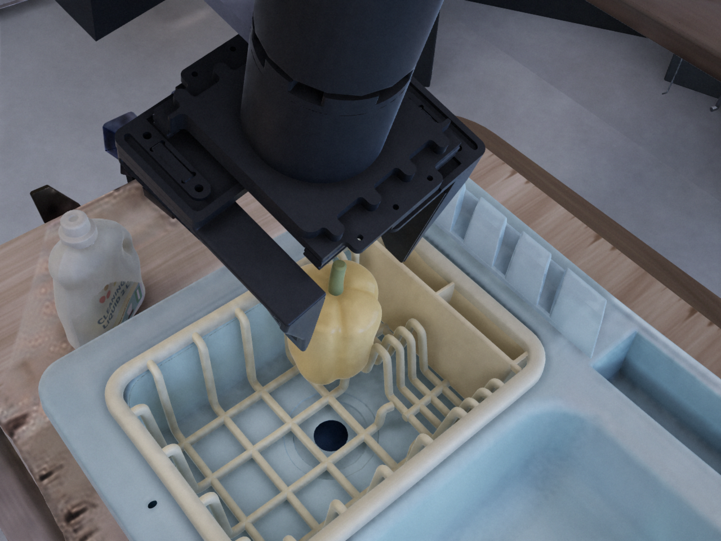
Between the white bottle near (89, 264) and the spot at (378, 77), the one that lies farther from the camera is the white bottle near (89, 264).
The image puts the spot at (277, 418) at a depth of 45.4 centimetres.
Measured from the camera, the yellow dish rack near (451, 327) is 43.5 centimetres away.
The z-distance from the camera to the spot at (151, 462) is 37.2 centimetres.
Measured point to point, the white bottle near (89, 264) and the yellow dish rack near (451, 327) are 19.7 centimetres apart.
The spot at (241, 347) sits 45.0 centimetres from the camera.
